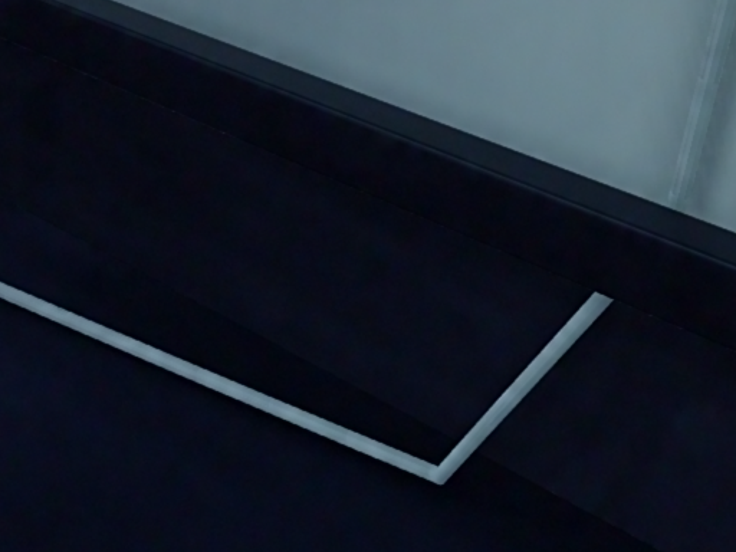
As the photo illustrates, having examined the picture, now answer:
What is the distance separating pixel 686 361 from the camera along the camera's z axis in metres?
0.414

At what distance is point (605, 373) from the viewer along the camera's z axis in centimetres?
43.7

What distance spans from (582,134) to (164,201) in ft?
0.703

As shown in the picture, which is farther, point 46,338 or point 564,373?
point 46,338

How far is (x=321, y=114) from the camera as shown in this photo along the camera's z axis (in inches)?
17.09

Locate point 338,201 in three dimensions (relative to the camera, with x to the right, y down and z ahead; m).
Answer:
(-0.011, -0.028, 0.496)

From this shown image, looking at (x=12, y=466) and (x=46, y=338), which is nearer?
(x=12, y=466)

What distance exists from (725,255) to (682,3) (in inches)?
3.10

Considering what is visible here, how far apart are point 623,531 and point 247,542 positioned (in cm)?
13.0

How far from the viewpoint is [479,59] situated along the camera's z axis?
440 millimetres

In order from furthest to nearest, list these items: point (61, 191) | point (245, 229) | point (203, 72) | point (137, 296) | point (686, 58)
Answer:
1. point (61, 191)
2. point (137, 296)
3. point (245, 229)
4. point (203, 72)
5. point (686, 58)

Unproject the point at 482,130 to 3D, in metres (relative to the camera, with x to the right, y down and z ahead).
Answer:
(0.039, -0.049, 0.450)

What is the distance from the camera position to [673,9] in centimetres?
38.6

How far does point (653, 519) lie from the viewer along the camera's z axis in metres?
0.445

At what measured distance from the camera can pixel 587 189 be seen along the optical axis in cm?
38.7

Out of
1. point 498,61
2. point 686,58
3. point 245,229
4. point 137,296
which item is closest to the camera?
point 686,58

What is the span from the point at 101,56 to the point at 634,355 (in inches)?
9.03

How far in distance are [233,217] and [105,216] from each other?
8.9 cm

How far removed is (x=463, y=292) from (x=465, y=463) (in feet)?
0.217

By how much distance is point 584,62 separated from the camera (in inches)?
16.26

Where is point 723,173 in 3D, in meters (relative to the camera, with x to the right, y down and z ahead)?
(0.105, -0.030, 0.393)

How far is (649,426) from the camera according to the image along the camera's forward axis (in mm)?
432

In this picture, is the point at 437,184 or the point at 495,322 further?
the point at 495,322
